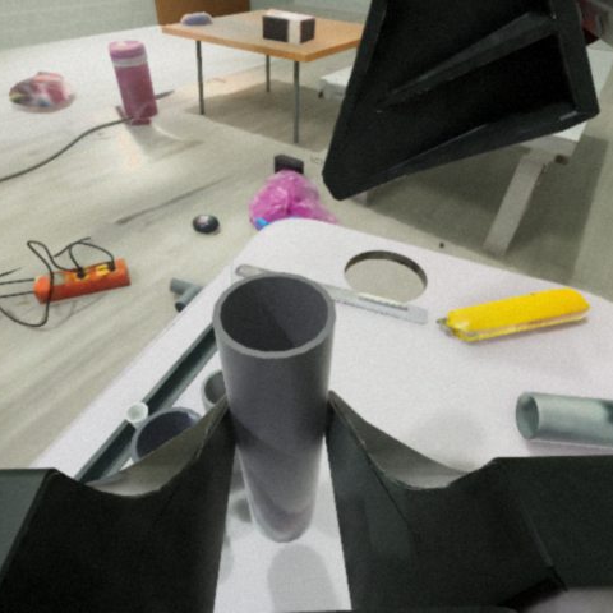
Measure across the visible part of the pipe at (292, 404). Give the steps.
Physical size ≈ 3.1 cm
Edges: (231, 416), (328, 397)
Size in the image = √((328 − 231)² + (416 − 397)²) = 99 px
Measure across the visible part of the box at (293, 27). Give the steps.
Physical size ≈ 15.7 cm
Edges: (261, 22), (315, 31)
Size in the image = √((315 − 261)² + (31 − 22)²) = 55 px
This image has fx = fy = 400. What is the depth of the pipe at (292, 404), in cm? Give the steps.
Distance from the camera = focal length × physical size / size in the image = 400 × 3.1 / 99 = 12.5 cm
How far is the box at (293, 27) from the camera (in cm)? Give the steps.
Distance from the camera = focal length × physical size / size in the image = 400 × 15.7 / 55 = 114.2 cm
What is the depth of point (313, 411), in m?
0.118
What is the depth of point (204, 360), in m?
0.324
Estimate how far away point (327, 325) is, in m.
0.103
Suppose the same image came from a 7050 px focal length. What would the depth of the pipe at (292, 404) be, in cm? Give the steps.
Distance from the camera = focal length × physical size / size in the image = 7050 × 3.1 / 99 = 220.8 cm
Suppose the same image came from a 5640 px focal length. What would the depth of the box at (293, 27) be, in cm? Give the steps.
Distance from the camera = focal length × physical size / size in the image = 5640 × 15.7 / 55 = 1610.0 cm
